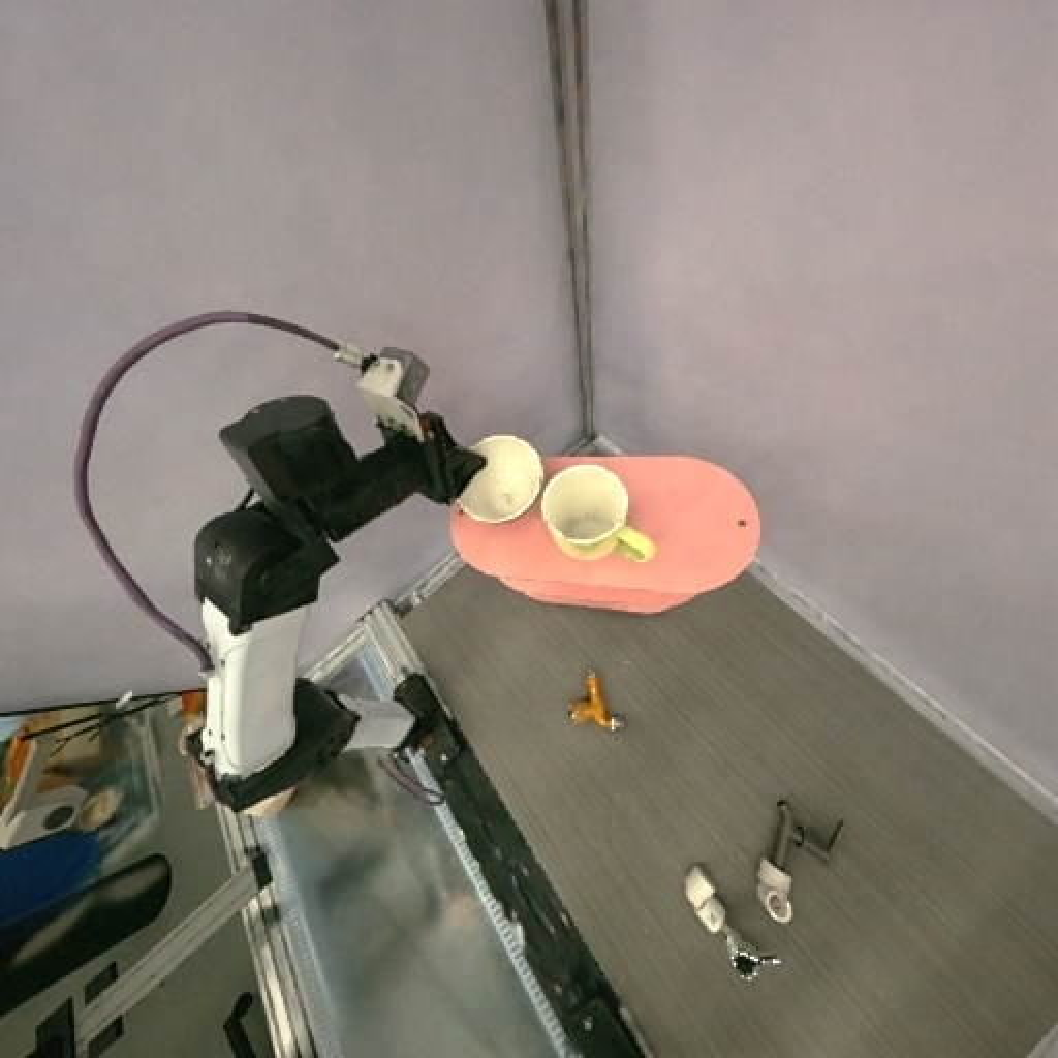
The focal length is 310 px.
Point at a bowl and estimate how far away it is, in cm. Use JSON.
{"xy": [511, 484], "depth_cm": 44.8}
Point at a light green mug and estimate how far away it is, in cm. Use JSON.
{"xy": [577, 509], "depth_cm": 40.2}
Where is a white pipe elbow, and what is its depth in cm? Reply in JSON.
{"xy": [709, 916], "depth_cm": 49.9}
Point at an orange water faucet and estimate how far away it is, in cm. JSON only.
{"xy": [596, 705], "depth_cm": 63.8}
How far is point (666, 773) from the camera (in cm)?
59.9
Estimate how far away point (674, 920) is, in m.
0.534
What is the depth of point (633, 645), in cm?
68.2
